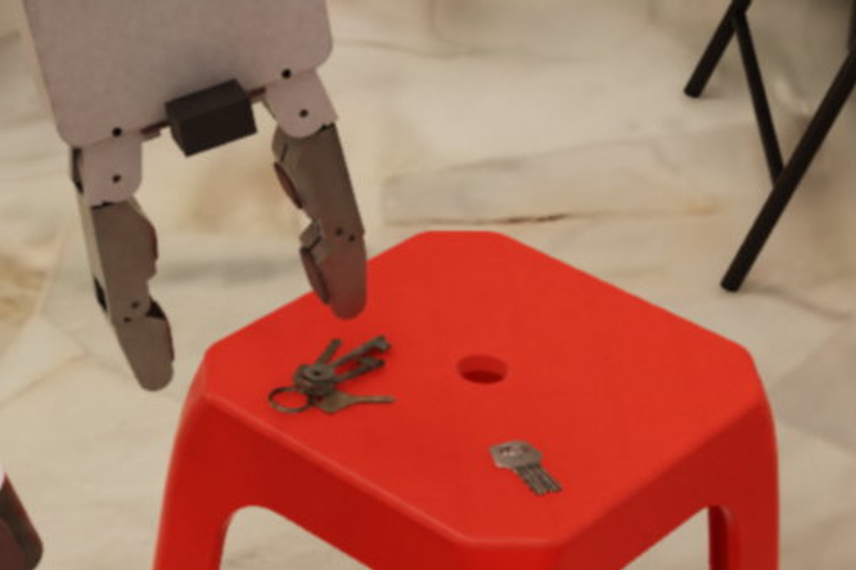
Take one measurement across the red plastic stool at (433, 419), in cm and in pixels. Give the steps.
True size: about 35.8 cm
Edges: (178, 419), (772, 419)
Apparent size = 772 - 178 = 594 px
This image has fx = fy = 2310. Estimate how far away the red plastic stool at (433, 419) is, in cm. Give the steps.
Distance from the camera = focal length * true size / apparent size = 2310 * 35.8 / 594 = 139.2 cm
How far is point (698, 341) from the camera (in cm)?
144.2
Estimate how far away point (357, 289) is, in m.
1.318
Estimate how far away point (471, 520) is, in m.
1.278
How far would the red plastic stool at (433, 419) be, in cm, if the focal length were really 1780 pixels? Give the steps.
Distance from the camera = focal length * true size / apparent size = 1780 * 35.8 / 594 = 107.3 cm
